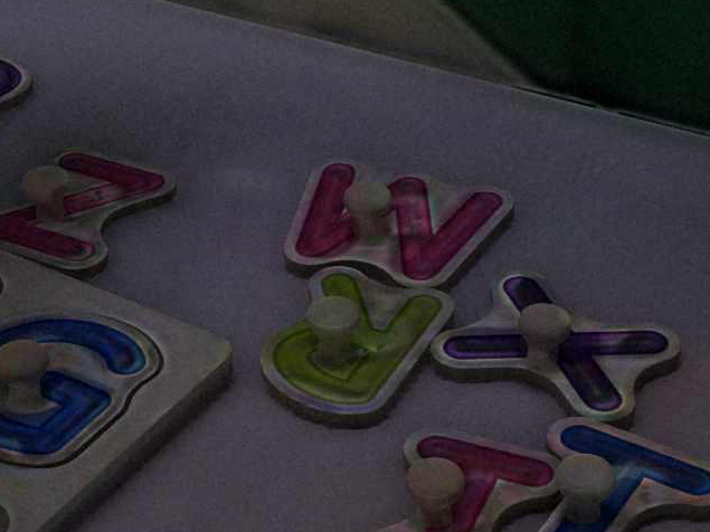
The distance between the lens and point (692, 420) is 14.4 inches.
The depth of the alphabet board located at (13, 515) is 13.2 inches.
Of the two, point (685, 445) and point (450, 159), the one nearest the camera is point (685, 445).
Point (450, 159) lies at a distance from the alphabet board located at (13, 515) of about 6.2 inches.
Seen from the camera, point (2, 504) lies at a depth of 13.3 inches.
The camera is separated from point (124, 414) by 14.1 inches.
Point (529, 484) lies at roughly 13.6 inches from the camera.
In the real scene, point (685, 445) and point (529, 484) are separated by 1.4 inches, point to point.
